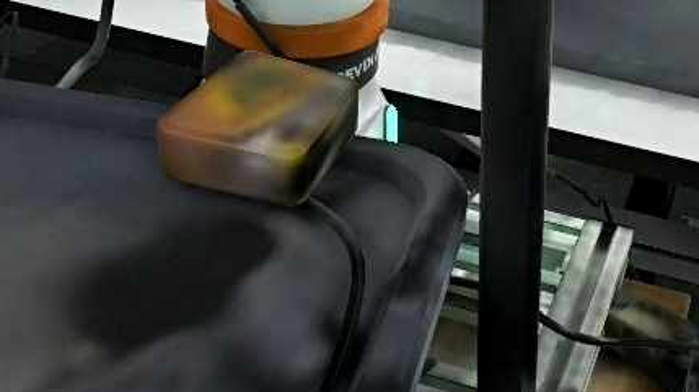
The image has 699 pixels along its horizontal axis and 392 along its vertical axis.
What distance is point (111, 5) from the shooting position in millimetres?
780

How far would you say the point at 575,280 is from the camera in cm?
82.5

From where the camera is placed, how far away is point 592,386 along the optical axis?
0.79m

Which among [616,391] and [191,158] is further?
[616,391]

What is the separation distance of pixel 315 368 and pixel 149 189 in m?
0.16

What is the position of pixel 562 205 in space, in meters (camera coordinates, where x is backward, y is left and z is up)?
(-1.027, -0.192, -0.009)

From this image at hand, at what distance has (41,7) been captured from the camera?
1.14 m

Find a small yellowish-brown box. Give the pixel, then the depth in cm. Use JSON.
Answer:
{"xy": [266, 98], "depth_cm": 60.3}

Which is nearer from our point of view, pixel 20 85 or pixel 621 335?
pixel 20 85

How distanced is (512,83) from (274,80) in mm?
157

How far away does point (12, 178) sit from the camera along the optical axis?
2.004ft

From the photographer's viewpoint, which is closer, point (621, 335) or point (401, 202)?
point (401, 202)

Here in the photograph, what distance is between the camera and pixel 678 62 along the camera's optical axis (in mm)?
1081

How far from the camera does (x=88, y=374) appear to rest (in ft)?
1.60

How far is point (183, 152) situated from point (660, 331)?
383 mm

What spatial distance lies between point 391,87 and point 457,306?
269mm

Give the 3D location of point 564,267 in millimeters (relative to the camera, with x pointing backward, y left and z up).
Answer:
(-844, -159, -53)

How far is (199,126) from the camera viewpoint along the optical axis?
583 millimetres
